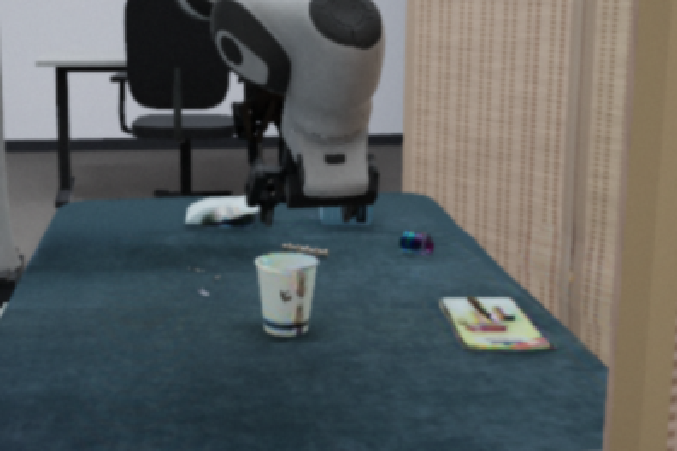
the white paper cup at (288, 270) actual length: 0.11 m.
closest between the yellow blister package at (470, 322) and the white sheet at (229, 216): The yellow blister package.
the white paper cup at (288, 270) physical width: 0.06 m.
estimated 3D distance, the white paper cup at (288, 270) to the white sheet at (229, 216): 0.57 m.
